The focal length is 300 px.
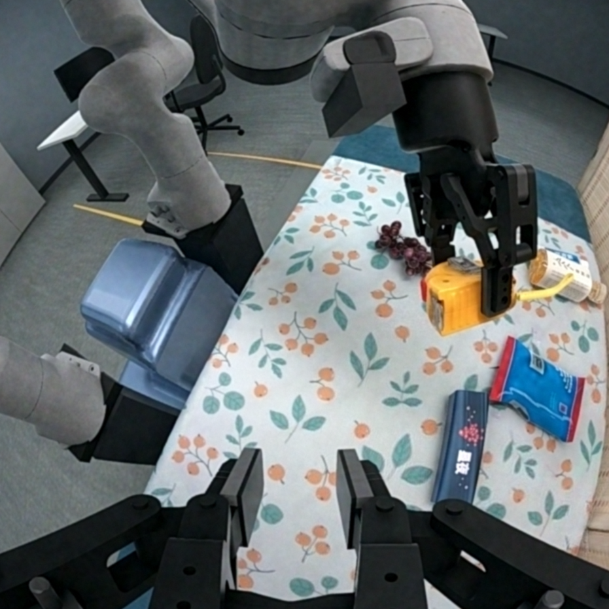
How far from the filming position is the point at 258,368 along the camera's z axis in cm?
46.8

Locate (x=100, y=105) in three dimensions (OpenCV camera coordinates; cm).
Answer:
(-28.5, -27.9, 29.3)

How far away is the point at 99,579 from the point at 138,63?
54.4cm

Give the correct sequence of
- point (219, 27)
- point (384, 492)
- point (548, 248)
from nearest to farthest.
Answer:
point (384, 492), point (219, 27), point (548, 248)

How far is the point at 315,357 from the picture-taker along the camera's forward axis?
0.466 metres

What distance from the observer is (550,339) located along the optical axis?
41.5 cm

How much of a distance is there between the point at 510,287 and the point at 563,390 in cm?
35.1

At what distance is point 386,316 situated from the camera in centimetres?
48.5

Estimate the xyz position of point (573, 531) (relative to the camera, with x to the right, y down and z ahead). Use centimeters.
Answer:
(42.7, 35.7, 24.5)

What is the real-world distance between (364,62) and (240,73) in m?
0.143

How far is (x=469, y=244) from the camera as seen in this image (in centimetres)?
53.6

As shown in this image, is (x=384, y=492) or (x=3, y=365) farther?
(x=3, y=365)

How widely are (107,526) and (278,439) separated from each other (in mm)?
387

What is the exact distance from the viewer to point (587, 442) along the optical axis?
31.2 cm

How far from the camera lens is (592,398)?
34.5 cm

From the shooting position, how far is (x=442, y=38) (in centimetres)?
11.7

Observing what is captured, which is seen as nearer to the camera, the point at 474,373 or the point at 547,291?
the point at 547,291
